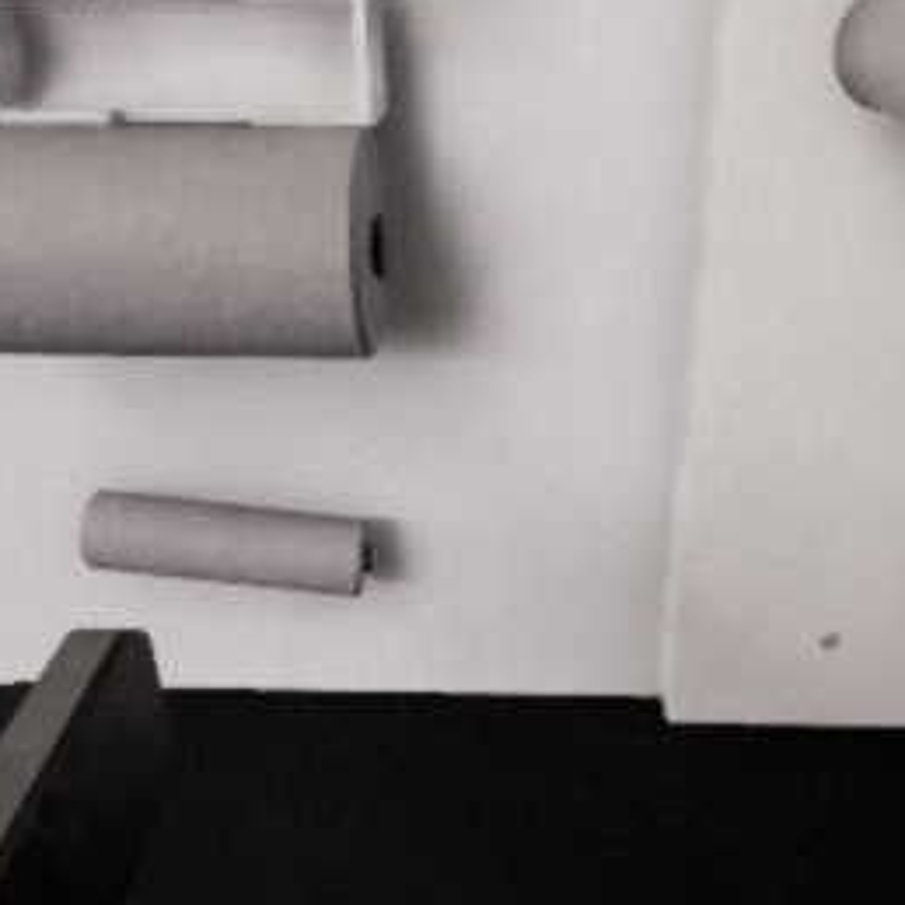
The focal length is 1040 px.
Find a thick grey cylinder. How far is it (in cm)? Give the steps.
Pixel: (19, 193)
Opposite edges: (147, 356), (150, 126)
Size in pixels = √((150 − 147)² + (356 − 126)²) = 230 px
True size ≈ 3.1 cm
Depth = focal length × true size / size in pixels = 1040 × 3.1 / 230 = 14.0 cm
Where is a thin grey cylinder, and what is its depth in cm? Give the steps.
Pixel: (134, 522)
Opposite edges: (81, 527), (373, 559)
Size in pixels = √((373 − 81)² + (559 − 527)²) = 294 px
True size ≈ 5.1 cm
Depth = focal length × true size / size in pixels = 1040 × 5.1 / 294 = 18.0 cm
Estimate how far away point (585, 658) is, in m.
0.206
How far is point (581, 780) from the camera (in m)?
0.230
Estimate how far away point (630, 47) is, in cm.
15.4
